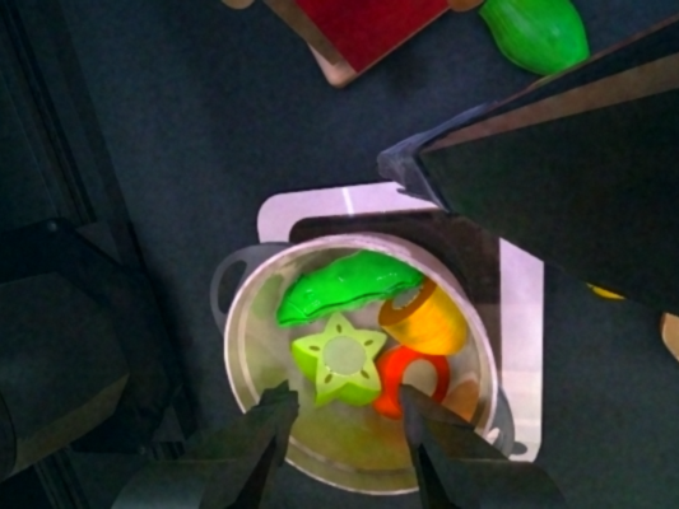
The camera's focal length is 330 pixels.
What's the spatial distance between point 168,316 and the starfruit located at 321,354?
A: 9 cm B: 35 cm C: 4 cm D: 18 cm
D
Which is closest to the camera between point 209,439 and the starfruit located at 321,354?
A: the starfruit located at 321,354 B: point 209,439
B
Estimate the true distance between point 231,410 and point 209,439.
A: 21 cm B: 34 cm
A
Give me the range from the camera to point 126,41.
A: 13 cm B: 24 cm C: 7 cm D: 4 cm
B
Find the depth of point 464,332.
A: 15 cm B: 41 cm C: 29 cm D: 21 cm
A
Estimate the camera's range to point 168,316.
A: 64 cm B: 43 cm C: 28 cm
C
